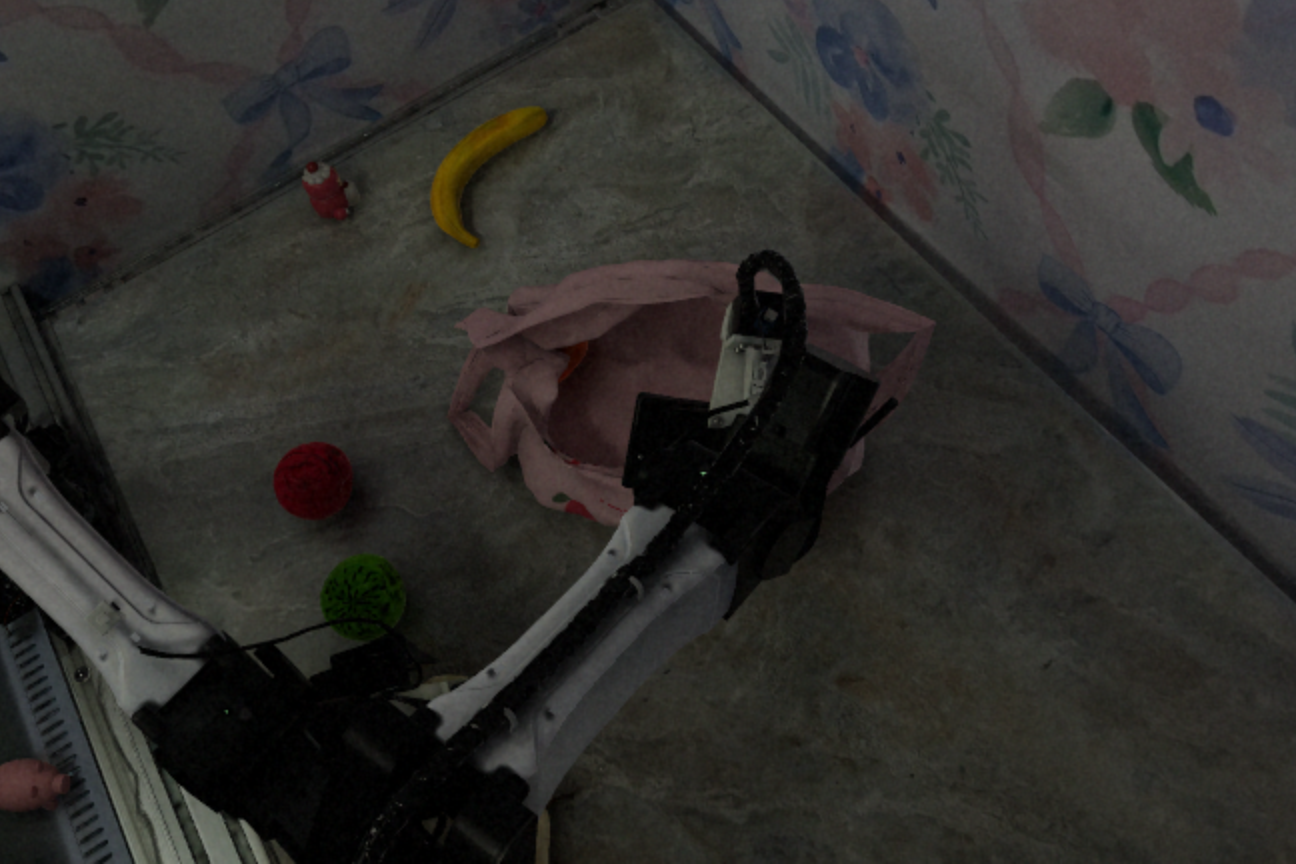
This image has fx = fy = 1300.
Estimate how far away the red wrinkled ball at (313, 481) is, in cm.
106.7
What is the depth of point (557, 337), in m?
1.065
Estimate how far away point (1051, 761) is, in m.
0.909
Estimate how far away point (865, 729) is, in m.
0.941
